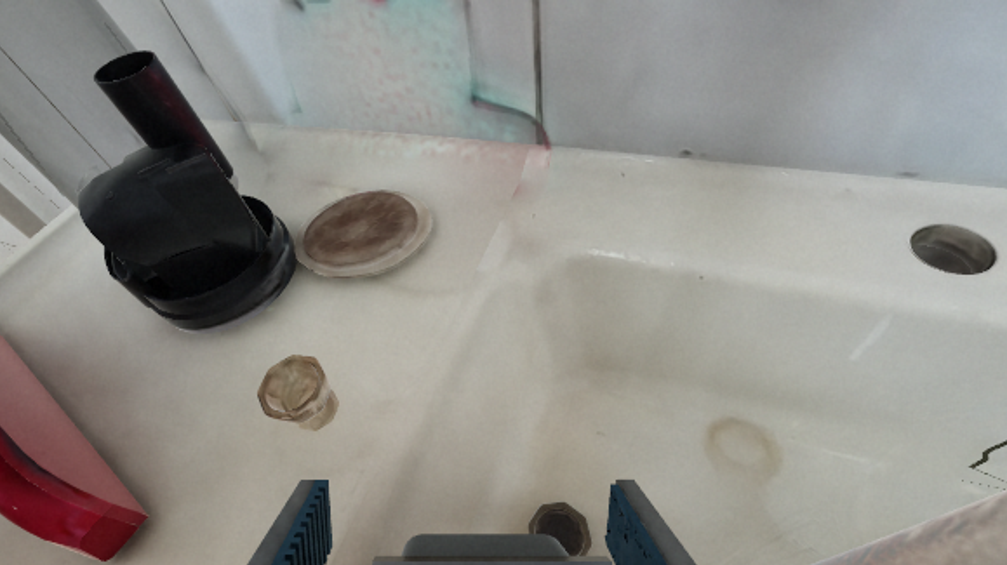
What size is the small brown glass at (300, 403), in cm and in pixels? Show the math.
Actual size ≈ 4.2 cm
Opposite edges: (279, 361), (313, 430)
Size in the image = √((313 - 279)² + (430 - 361)²) = 77 px
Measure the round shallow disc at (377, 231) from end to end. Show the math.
Actual size ≈ 9.9 cm
Opposite edges: (295, 248), (430, 221)
Size in the image = √((430 - 295)² + (248 - 221)²) = 138 px
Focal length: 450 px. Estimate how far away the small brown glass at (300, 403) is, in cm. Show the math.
Depth = focal length · actual size / size in the image = 450 · 4.2 / 77 = 24.5 cm
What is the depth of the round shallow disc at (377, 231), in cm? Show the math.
Depth = focal length · actual size / size in the image = 450 · 9.9 / 138 = 32.3 cm
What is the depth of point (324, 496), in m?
0.14
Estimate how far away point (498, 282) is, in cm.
28.1
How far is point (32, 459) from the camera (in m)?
0.19
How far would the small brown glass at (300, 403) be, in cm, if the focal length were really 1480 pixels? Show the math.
Depth = focal length · actual size / size in the image = 1480 · 4.2 / 77 = 80.7 cm
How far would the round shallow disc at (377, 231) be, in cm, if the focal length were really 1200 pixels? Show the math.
Depth = focal length · actual size / size in the image = 1200 · 9.9 / 138 = 86.1 cm
